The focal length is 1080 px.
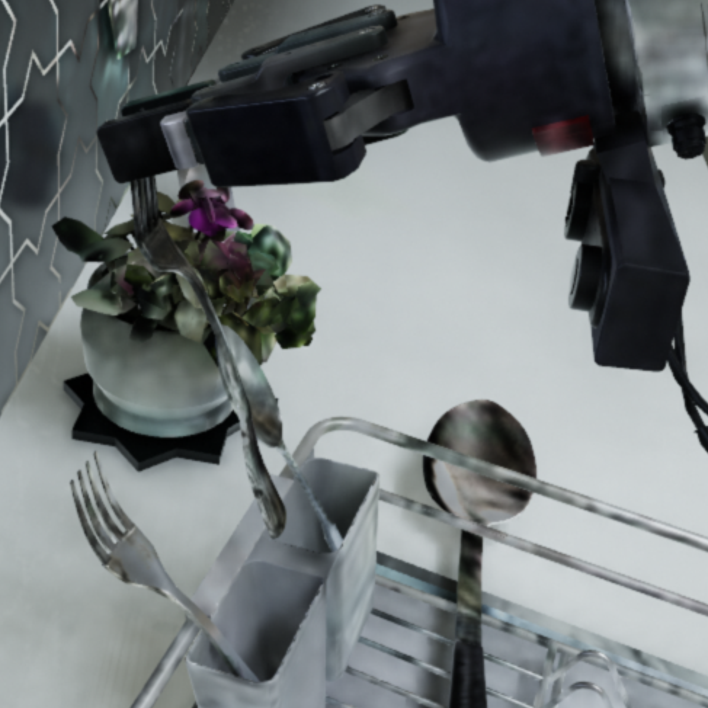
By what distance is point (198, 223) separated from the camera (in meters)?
0.686

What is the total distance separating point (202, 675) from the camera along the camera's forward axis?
45.8cm

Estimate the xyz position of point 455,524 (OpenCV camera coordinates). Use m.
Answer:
(0.058, 0.098, 0.618)

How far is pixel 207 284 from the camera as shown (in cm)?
66.5

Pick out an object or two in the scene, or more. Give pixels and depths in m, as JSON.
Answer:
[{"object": "black handled utensil", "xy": [467, 662], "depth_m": 0.594}, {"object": "steel fork", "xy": [122, 557], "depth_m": 0.461}, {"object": "metal dish rack", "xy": [681, 691], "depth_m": 0.619}]

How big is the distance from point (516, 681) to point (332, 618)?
0.156 m

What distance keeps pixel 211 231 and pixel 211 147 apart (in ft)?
1.153

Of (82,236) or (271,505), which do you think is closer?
(271,505)

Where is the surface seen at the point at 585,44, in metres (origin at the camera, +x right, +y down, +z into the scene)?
(0.068, -0.091, 0.323)

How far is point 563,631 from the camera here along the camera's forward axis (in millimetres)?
672

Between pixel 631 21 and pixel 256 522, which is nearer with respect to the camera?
pixel 631 21

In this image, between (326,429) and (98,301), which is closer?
(326,429)

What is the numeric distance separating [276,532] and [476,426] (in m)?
0.325

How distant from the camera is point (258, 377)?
0.560 meters

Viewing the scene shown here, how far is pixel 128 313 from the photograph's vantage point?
718mm

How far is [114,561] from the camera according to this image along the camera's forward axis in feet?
1.497

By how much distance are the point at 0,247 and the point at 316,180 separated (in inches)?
17.12

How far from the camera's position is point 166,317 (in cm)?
68.3
